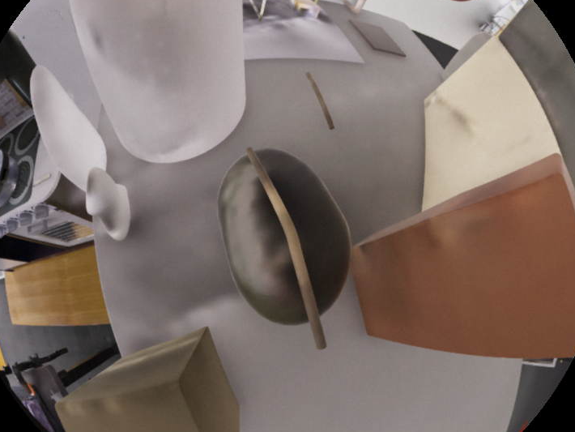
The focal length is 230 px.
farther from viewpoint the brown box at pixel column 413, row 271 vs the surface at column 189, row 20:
The brown box at pixel column 413, row 271.
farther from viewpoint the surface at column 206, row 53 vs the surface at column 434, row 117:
The surface at column 434, row 117.
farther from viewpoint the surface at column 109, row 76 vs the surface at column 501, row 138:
The surface at column 501, row 138.
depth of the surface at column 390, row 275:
0.098 meters.
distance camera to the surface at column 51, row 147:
0.058 meters.
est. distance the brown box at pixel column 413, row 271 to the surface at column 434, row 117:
0.178 meters.
